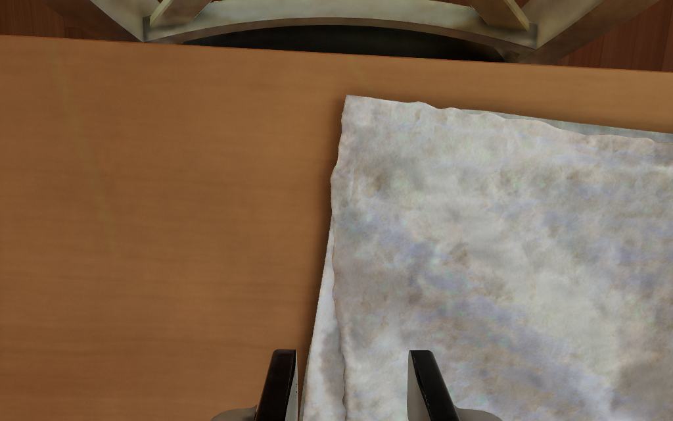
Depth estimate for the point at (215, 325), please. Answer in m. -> It's roughly 0.208 m from the lens.
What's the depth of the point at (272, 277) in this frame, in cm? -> The point at (272, 277) sits about 20.3 cm away.
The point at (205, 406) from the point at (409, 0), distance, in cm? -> Straight line: 31.0 cm.
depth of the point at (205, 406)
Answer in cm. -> Its depth is about 21.7 cm.
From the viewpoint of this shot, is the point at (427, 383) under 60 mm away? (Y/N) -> N
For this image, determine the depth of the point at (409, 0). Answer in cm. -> It's about 37.1 cm away.
